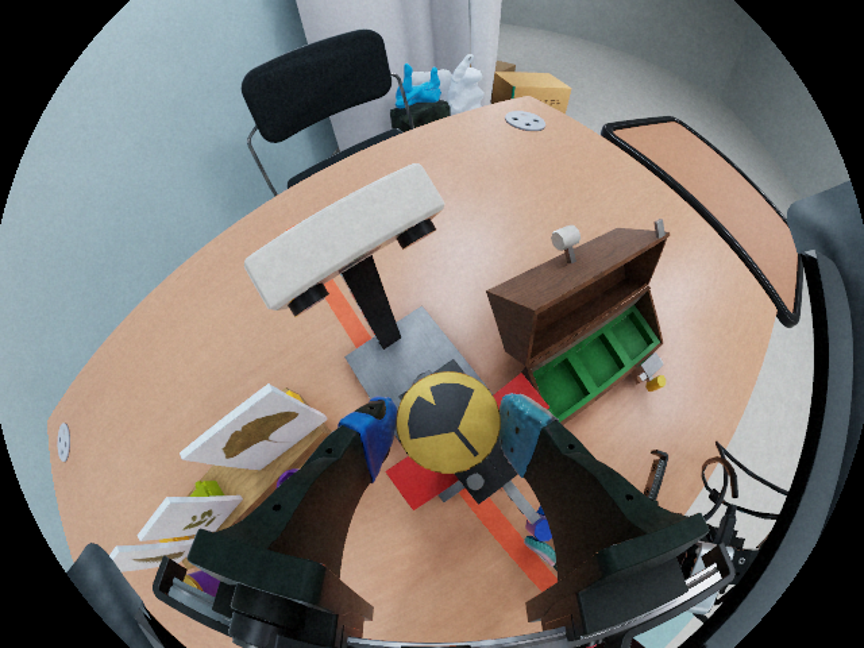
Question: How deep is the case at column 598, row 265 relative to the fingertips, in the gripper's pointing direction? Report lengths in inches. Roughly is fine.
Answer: 5 in ahead.

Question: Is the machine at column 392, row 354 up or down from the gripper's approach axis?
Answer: Move down.

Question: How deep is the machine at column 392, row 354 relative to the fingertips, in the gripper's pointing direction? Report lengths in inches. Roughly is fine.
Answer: 6 in ahead.

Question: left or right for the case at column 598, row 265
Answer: I'd say right.

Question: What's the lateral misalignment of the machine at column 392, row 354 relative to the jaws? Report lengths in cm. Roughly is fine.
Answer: Maybe 5 cm to the left.

